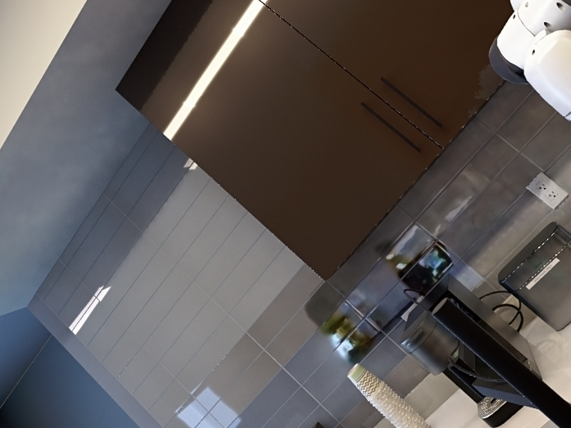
Query: In three-dimensional space, how far apart are the point at (524, 325) and the point at (270, 236)?
Result: 0.97 m
Query: In three-dimensional space, how far apart are the point at (265, 371) and the metallic grey bin at (559, 262)?
Result: 1.20 m
Query: In three-dimensional space, how far apart are the point at (121, 172) and the point at (281, 390)?
Result: 1.15 m
Query: In three-dimensional space, how far apart are the point at (293, 351) and the point at (450, 341)?
Result: 0.79 m
Query: Depth estimate for the metallic grey bin at (559, 262), please.
Result: 1.42 m
Query: Depth comparison between the point at (270, 236) and the point at (524, 325): which is farther?
Result: the point at (270, 236)
Query: the depth at the point at (293, 351)?
Result: 2.01 m
Query: Could you estimate how far the point at (121, 172) is from the camera?
Result: 2.18 m
